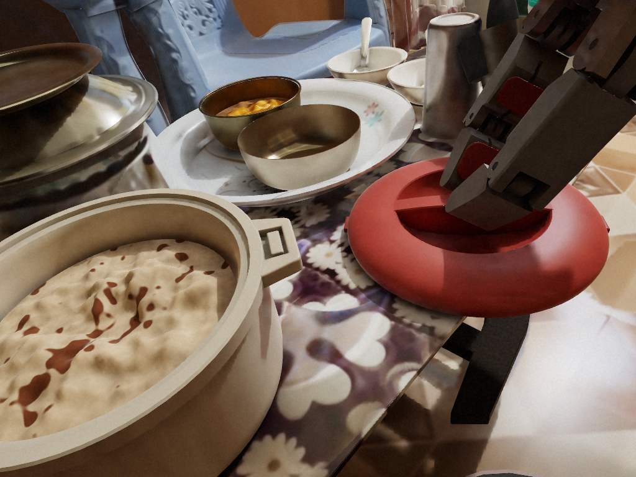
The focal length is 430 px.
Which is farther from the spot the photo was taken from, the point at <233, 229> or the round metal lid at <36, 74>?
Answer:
round metal lid at <36, 74>
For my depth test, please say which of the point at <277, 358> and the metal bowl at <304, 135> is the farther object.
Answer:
metal bowl at <304, 135>
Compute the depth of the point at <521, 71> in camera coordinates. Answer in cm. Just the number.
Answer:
30.1
